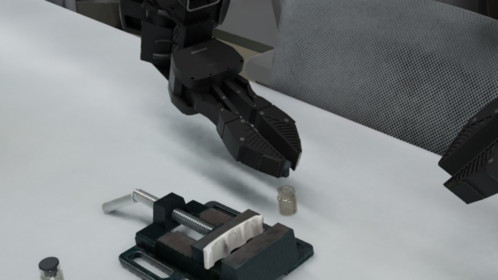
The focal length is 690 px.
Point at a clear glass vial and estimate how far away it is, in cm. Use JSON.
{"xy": [284, 209], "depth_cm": 74.6}
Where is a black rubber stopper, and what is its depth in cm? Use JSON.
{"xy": [44, 264], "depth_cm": 65.1}
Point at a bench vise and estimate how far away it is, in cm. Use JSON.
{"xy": [241, 251], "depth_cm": 62.5}
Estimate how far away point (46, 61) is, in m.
1.292
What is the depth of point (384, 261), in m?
0.667
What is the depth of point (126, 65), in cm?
123.1
